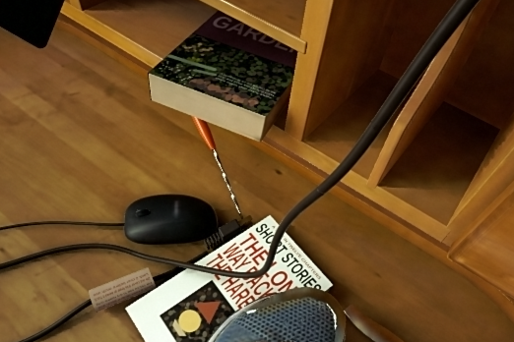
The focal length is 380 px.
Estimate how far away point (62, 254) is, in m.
0.405
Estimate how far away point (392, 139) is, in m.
0.257
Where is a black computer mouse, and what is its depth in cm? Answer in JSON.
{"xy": [173, 220], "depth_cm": 41.3}
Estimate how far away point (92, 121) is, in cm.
51.7
